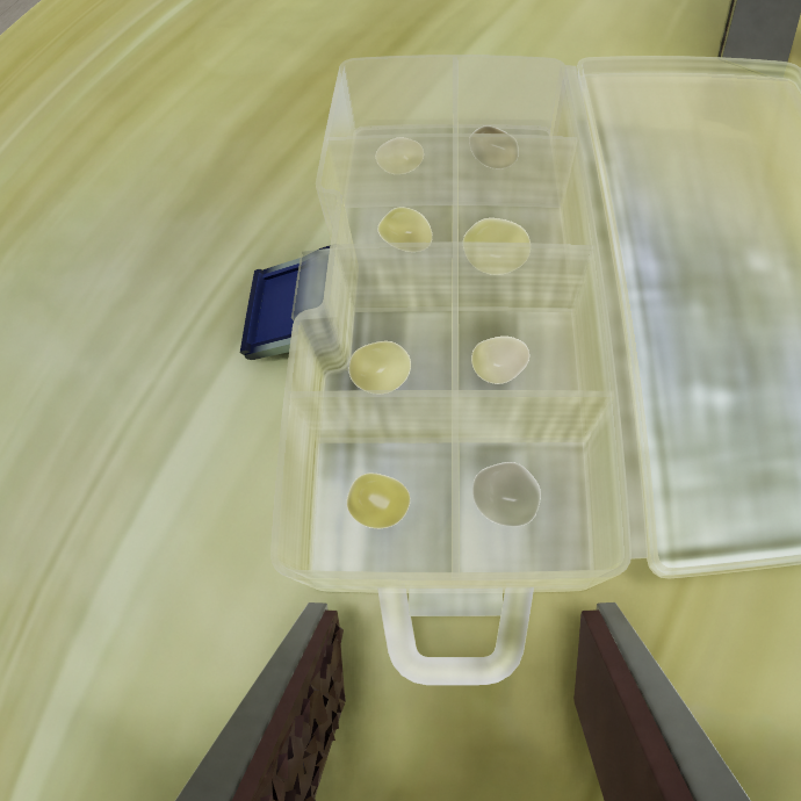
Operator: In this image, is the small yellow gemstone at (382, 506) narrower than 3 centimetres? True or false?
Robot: True.
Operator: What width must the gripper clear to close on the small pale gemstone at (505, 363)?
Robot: 1.3 centimetres.
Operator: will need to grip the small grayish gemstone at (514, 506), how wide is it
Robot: 1.4 centimetres.
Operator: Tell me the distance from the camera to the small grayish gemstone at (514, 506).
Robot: 12.0 centimetres.
